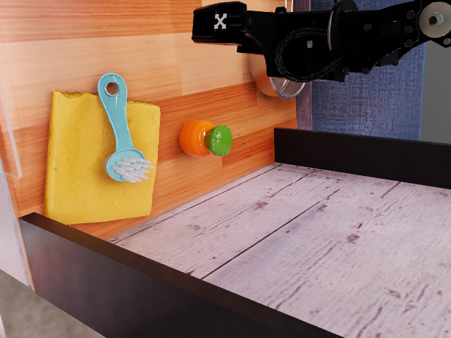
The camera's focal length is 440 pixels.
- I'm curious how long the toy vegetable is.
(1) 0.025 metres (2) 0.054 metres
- 2
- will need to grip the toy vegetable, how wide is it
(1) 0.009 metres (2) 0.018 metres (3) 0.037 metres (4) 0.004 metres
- 3
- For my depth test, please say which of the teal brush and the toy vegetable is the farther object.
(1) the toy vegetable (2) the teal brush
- 1
